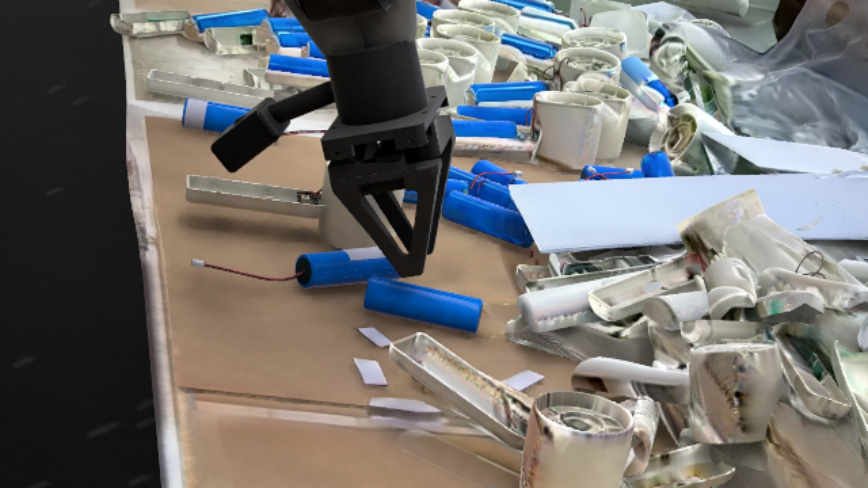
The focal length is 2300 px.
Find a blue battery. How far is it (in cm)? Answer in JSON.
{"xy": [391, 292], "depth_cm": 146.0}
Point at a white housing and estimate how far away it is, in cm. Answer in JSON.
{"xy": [567, 457], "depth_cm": 123.0}
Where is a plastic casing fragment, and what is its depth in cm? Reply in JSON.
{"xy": [699, 225], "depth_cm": 147.1}
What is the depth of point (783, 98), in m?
1.984
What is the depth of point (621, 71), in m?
1.947
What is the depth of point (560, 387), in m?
1.411
